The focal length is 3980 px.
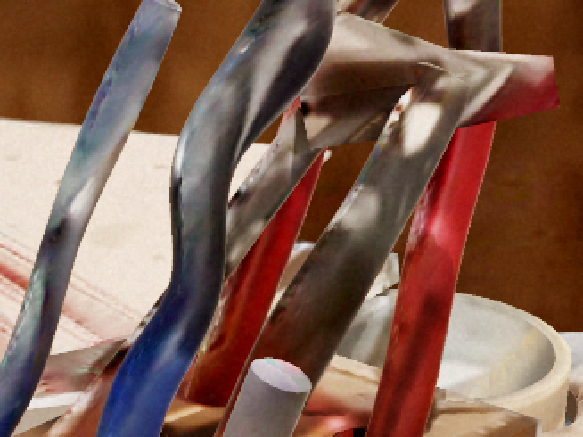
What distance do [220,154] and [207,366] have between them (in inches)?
4.55

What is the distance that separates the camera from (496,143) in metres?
1.592

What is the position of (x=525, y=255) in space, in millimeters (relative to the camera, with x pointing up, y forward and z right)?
(-15, 1614, 95)

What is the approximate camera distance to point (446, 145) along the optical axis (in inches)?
33.66

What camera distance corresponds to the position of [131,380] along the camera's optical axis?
820 millimetres

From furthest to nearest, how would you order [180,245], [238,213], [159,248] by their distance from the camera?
1. [159,248]
2. [238,213]
3. [180,245]

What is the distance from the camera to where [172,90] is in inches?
61.33

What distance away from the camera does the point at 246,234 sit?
2.856 feet

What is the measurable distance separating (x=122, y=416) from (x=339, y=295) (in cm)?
5.5

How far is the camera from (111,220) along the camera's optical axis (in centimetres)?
106.6

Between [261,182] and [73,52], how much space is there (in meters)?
0.683

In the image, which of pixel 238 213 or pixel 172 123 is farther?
pixel 172 123

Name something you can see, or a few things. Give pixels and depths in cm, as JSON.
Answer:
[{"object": "grey rod", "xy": [264, 395], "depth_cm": 72.9}, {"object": "blue handled pliers", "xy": [277, 27], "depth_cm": 81.6}]

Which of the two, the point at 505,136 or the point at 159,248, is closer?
the point at 159,248

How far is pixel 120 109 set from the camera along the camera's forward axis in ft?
2.733

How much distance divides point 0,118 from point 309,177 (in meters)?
0.247

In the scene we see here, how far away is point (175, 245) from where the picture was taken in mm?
817

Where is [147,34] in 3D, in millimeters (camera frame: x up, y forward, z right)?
(38, 829, -30)
